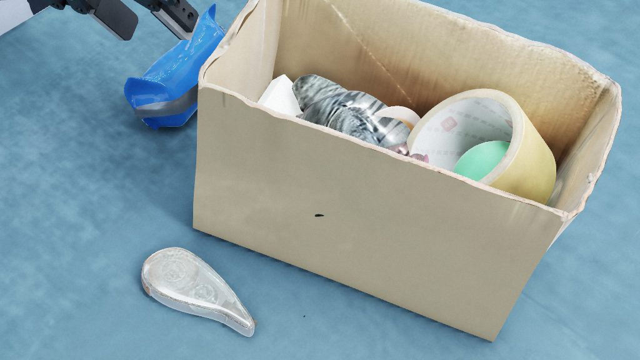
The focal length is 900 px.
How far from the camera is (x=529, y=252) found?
0.53 meters

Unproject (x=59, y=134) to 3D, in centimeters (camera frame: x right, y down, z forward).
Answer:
(-20.0, -3.5, 69.2)

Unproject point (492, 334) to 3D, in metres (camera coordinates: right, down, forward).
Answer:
(0.117, 0.105, 0.612)

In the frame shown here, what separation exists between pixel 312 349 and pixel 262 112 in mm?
176

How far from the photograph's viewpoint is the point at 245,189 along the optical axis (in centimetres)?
59.0

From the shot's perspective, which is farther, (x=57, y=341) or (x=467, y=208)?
(x=57, y=341)

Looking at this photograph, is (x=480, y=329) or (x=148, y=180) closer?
(x=480, y=329)

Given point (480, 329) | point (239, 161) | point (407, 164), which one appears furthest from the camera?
point (480, 329)

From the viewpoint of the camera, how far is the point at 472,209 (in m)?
0.52

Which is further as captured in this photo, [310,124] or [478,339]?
[478,339]

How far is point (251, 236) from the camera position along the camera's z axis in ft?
2.06

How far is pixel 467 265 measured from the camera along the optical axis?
56.2cm

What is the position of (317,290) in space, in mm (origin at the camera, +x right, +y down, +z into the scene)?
(-2, 78, 632)

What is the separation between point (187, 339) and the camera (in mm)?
600

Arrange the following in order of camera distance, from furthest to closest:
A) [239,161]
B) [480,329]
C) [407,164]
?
[480,329], [239,161], [407,164]

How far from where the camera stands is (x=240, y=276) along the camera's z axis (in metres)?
0.63

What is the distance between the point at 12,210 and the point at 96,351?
130 mm

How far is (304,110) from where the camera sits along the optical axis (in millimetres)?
648

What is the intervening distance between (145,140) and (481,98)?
26.1cm

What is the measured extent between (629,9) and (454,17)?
338 millimetres

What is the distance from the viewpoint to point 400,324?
623mm

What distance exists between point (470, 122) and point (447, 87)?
2.9 centimetres

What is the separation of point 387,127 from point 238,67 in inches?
4.27
